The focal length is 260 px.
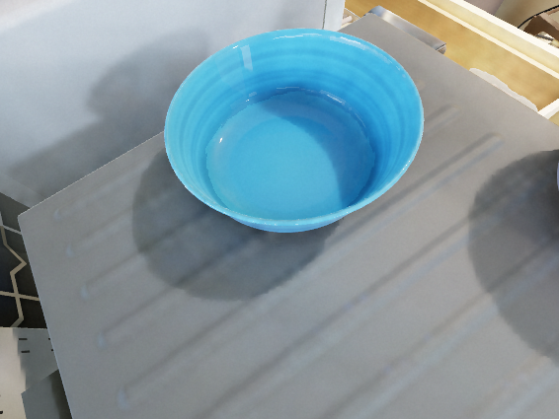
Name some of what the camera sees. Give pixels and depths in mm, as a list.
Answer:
- blue bowl (289,166): 159 mm

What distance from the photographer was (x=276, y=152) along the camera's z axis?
0.536ft

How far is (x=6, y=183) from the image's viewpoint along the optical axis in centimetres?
22.8

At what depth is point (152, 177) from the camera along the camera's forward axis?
162 millimetres

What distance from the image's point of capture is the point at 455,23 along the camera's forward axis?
729 millimetres

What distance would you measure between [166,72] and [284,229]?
8.36 inches

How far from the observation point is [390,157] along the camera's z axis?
0.437 feet

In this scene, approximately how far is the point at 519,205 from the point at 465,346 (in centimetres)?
7.9

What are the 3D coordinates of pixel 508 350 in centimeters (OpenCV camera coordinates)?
(9.5, 6.0, 11.9)

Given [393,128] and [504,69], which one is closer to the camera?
[393,128]

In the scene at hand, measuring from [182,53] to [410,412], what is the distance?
0.964 feet

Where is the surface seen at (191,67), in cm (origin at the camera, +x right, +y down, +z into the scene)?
(-8.7, -13.4, 25.2)

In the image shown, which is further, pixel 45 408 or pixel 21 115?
pixel 21 115

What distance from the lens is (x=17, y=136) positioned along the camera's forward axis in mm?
206

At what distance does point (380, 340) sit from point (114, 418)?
0.410 feet

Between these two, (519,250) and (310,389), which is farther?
(519,250)

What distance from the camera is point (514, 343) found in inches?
4.72

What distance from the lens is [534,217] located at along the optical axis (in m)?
0.146
